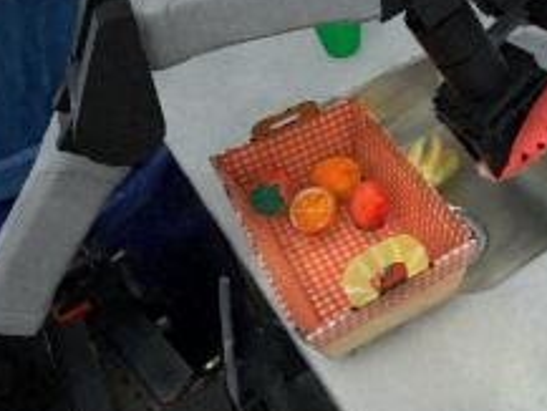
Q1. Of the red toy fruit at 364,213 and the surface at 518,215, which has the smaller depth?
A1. The red toy fruit at 364,213, by the look of it.

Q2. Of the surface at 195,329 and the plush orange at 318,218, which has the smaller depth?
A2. The plush orange at 318,218, by the look of it.

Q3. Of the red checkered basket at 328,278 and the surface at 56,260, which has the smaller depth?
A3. The surface at 56,260, by the look of it.

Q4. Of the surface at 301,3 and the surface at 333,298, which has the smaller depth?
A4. The surface at 301,3, by the look of it.

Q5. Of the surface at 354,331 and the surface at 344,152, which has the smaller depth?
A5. The surface at 354,331, by the look of it.

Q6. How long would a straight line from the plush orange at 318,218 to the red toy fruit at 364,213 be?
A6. About 4.9 cm.

